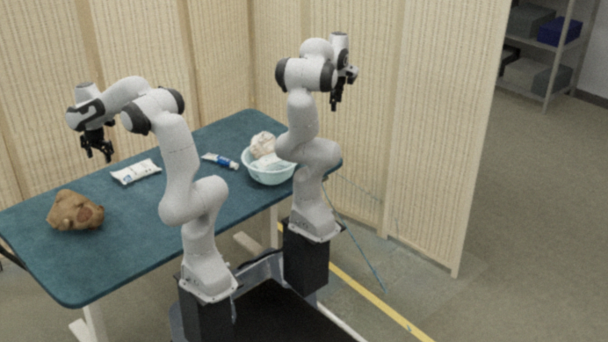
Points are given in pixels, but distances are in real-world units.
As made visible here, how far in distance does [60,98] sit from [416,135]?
1.807m

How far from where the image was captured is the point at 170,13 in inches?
124.43

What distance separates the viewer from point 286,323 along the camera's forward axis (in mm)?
2800

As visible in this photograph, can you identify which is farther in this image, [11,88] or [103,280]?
[11,88]

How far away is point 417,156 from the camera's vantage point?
3.176 meters

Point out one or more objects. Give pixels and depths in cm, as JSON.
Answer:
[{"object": "pale blue basin", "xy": [267, 176], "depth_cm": 268.5}, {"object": "white wipes pack", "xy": [137, 168], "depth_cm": 277.1}, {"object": "brown plush toy", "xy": [73, 213], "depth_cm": 241.3}]

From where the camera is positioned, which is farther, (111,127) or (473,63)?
(111,127)

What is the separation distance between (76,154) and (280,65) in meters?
1.686

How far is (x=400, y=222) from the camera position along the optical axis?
3.468 metres

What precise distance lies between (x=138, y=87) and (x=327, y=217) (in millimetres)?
878

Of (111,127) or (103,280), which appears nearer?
(103,280)

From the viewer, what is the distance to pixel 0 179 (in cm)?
315.9

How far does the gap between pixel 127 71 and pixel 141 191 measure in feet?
2.753

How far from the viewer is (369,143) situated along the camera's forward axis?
3358 mm

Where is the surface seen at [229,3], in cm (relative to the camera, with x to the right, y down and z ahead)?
(-41.5, -93.4, 346.3)

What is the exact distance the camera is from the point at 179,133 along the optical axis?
195.3 centimetres

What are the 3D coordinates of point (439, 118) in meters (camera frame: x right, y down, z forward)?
(0.653, -0.254, 2.980)

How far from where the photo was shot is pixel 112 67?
3.186 m
